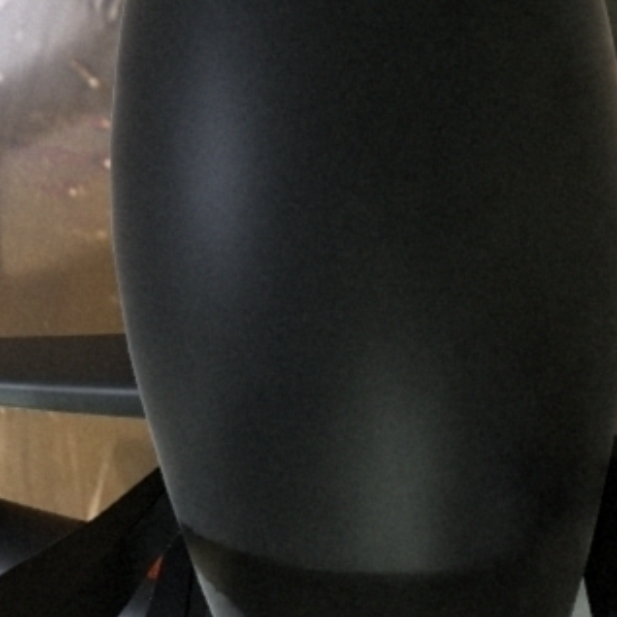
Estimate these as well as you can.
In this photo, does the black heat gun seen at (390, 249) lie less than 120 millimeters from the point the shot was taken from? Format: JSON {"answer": true}
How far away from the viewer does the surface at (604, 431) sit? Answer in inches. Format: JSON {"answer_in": 2.6}
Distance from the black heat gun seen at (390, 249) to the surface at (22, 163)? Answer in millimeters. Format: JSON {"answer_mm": 172}
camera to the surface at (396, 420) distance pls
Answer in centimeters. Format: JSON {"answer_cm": 5.2}
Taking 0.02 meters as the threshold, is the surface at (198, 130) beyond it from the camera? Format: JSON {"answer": true}
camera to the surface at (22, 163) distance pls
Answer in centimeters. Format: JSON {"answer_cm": 18.2}
